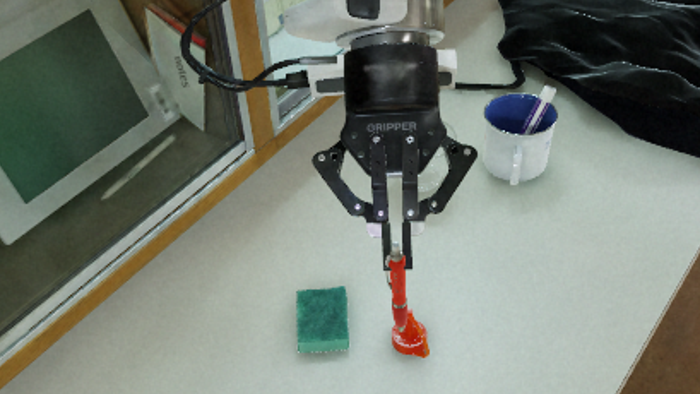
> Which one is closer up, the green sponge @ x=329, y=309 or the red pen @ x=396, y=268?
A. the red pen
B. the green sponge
A
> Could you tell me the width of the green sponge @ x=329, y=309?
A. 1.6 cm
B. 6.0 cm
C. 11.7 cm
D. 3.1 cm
B
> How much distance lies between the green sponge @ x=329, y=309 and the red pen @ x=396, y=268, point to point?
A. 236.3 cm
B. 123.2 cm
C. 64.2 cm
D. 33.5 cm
D
